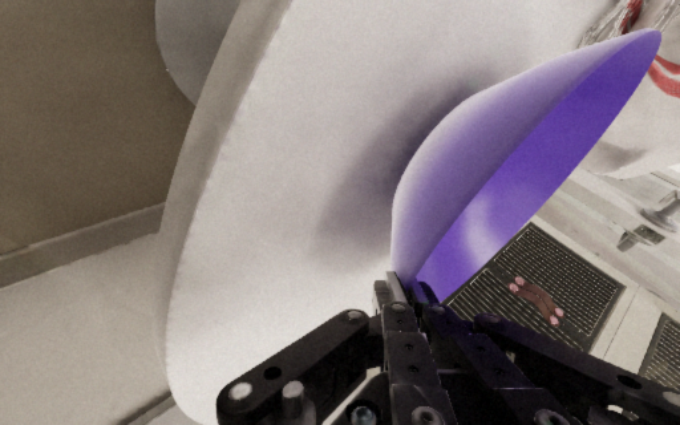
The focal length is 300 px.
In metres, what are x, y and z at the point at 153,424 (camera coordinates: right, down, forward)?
(-0.358, 0.407, 0.569)

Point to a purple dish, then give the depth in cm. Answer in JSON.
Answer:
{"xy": [458, 207], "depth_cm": 11.2}

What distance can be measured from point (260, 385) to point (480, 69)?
0.627 feet

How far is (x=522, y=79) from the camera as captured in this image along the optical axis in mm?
128

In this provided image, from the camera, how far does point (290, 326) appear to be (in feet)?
0.806

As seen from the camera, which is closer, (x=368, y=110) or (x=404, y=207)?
(x=368, y=110)

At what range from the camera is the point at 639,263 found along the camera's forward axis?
1.128m

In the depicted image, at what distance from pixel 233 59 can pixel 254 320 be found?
0.159 m

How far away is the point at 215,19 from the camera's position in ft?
2.332

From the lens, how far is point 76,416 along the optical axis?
1.866 ft

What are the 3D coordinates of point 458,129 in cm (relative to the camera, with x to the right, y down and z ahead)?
(5.5, -3.9, 13.8)

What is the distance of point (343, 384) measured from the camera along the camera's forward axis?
0.329ft

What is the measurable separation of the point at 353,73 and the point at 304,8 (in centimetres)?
3.2

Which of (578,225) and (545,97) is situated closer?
(545,97)

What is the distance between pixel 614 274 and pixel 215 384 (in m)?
0.756

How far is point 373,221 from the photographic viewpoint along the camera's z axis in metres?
0.217

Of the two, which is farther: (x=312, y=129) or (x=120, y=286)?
(x=120, y=286)

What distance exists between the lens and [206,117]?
0.103 meters
